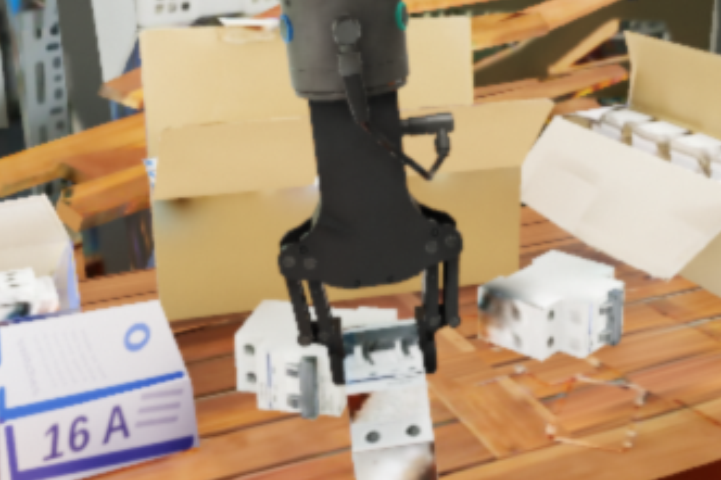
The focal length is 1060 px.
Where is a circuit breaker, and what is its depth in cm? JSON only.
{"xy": [376, 415], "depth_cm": 51.8}
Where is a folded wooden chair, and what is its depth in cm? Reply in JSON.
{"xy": [96, 159], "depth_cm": 108.0}
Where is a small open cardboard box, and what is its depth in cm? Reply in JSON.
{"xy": [100, 407], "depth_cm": 56.8}
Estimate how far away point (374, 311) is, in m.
0.69
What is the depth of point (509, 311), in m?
0.72
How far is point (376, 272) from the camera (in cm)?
51.9
